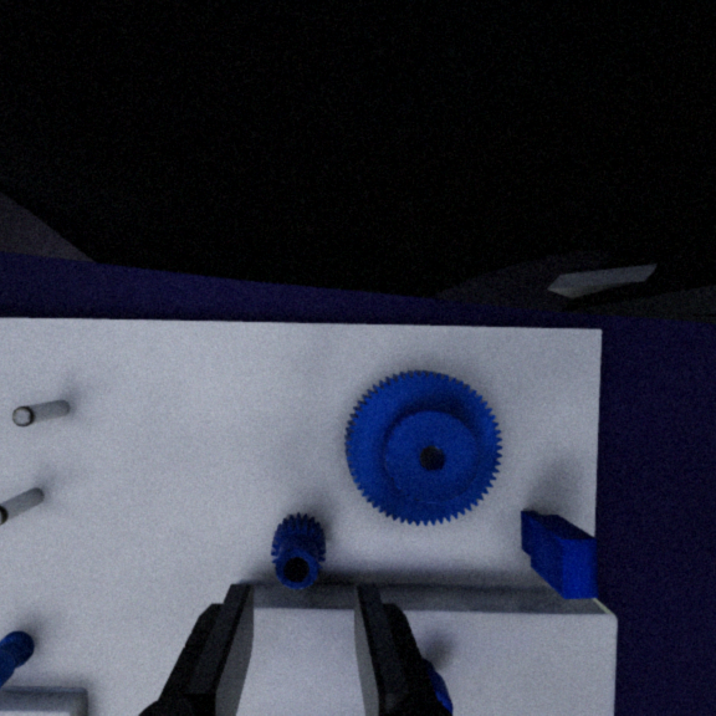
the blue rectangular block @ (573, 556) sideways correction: right: 0.094m
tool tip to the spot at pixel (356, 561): 0.045m
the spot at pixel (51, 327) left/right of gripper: left
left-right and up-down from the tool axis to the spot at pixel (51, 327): left: 0.109m; up: 0.097m
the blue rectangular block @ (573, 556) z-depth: 0.111m
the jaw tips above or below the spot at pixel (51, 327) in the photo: below
